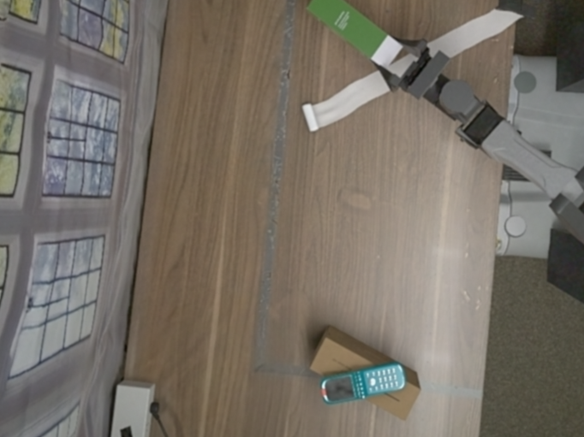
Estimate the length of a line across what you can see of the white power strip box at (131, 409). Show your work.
Physical span ≈ 8.5 cm
Edges: (114, 408), (157, 413)
Apparent span = √((157 - 114)² + (413 - 408)²) = 43 px
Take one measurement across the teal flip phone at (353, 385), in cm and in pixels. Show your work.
Physical span ≈ 15.6 cm
Edges: (322, 392), (404, 374)
Apparent span = √((404 - 322)² + (392 - 374)²) = 84 px
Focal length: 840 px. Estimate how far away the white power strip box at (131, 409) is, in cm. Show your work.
Distance from the camera = focal length × physical span / apparent span = 840 × 8.5 / 43 = 166.0 cm
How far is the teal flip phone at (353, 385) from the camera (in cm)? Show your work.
Distance from the camera = focal length × physical span / apparent span = 840 × 15.6 / 84 = 156.0 cm
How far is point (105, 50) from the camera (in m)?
1.38
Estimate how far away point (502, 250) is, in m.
2.23
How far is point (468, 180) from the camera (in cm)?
173.5
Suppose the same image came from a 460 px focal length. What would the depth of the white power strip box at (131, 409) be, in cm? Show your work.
Distance from the camera = focal length × physical span / apparent span = 460 × 8.5 / 43 = 90.9 cm
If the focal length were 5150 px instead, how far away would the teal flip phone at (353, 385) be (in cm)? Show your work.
Distance from the camera = focal length × physical span / apparent span = 5150 × 15.6 / 84 = 956.4 cm
